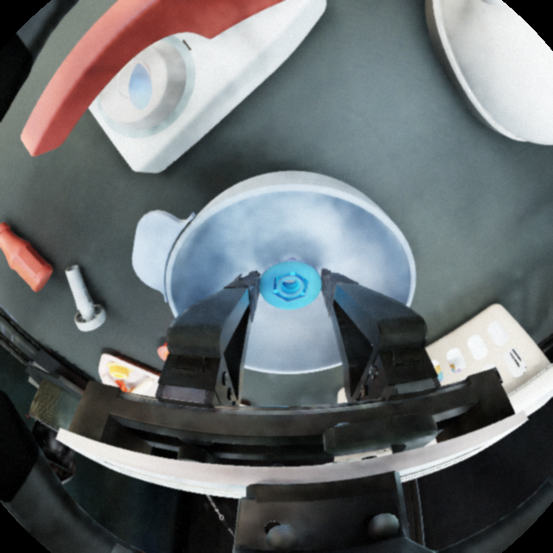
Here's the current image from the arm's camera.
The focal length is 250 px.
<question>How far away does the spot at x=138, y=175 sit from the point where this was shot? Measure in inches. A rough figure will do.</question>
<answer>The camera is 5 in from the spot at x=138, y=175.</answer>
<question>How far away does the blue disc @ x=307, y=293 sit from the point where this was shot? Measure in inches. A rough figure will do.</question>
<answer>The camera is 6 in from the blue disc @ x=307, y=293.</answer>
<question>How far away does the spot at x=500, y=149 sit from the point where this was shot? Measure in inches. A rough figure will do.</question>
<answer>The camera is 4 in from the spot at x=500, y=149.</answer>
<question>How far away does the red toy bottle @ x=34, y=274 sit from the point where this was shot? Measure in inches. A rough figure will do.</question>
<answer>The camera is 6 in from the red toy bottle @ x=34, y=274.</answer>
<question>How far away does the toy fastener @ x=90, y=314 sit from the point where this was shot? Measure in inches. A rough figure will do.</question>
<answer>The camera is 7 in from the toy fastener @ x=90, y=314.</answer>
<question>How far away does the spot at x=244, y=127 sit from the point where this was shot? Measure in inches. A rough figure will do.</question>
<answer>The camera is 4 in from the spot at x=244, y=127.</answer>
